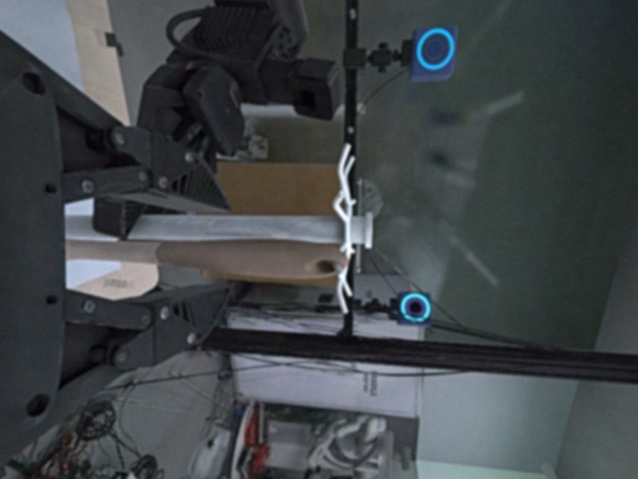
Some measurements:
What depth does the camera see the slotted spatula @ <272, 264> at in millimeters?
176

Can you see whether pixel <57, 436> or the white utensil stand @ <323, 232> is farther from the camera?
pixel <57, 436>

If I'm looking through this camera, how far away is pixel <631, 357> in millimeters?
1080

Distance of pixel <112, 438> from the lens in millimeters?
1289

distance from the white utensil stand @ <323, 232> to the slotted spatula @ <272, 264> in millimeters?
48

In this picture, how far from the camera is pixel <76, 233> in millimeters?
243

